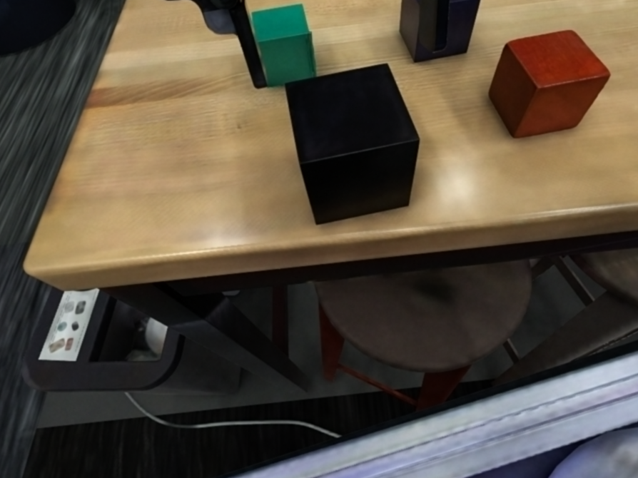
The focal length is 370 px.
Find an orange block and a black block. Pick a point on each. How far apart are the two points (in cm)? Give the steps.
Orange block: at (527, 78), depth ~ 24.5 cm
Black block: at (345, 180), depth ~ 21.5 cm
Difference in the image plane ~ 14.0 cm
Depth difference = 24.5 - 21.5 = 3.0 cm
Total distance = sqrt(difference in the image plane**2 + depth difference**2) = sqrt(14.0**2 + 3.0**2) = 14.3 cm
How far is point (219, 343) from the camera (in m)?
0.507
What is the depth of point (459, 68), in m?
0.323
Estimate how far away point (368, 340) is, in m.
0.504
